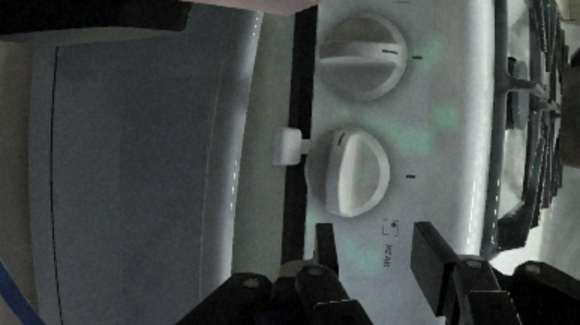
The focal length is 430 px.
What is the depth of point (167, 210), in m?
0.399
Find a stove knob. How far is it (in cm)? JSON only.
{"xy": [340, 155], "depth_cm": 24.8}
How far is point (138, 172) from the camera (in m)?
0.431
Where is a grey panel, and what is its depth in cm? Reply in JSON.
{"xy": [41, 128], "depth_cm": 64.0}
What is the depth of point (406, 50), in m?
0.260
